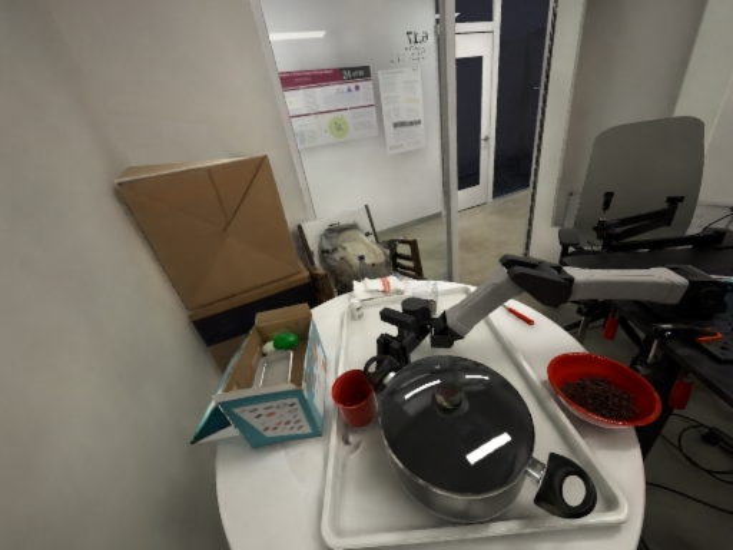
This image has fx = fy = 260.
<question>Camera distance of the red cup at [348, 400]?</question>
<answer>0.608 m</answer>
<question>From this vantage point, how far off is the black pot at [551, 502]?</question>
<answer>0.323 m</answer>
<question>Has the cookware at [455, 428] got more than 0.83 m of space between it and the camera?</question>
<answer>no</answer>
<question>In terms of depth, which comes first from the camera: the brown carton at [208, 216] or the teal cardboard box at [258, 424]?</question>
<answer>the teal cardboard box</answer>
